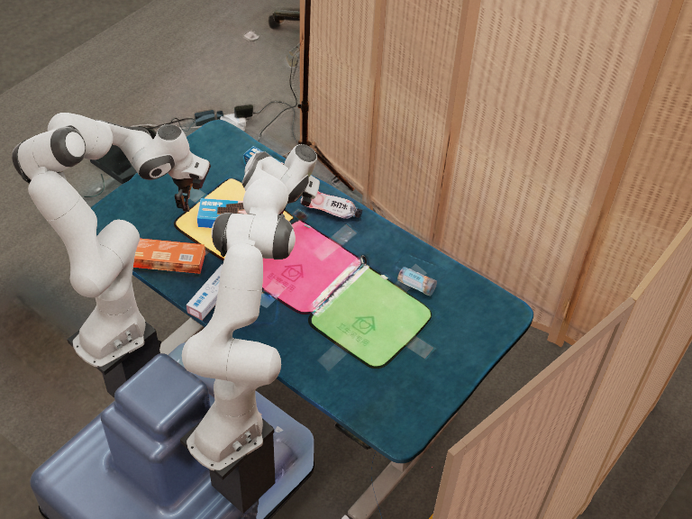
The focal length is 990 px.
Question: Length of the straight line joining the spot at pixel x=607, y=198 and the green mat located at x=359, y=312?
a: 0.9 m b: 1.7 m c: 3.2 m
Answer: a: 0.9 m

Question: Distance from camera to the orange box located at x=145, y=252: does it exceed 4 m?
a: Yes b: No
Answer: b: No

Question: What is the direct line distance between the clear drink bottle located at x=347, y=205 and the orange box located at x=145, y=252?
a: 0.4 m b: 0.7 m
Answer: b: 0.7 m

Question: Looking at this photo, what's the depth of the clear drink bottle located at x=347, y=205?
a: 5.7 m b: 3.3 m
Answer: b: 3.3 m

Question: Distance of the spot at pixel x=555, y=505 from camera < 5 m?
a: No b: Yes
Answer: b: Yes

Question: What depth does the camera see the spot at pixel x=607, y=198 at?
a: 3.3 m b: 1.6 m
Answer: a: 3.3 m

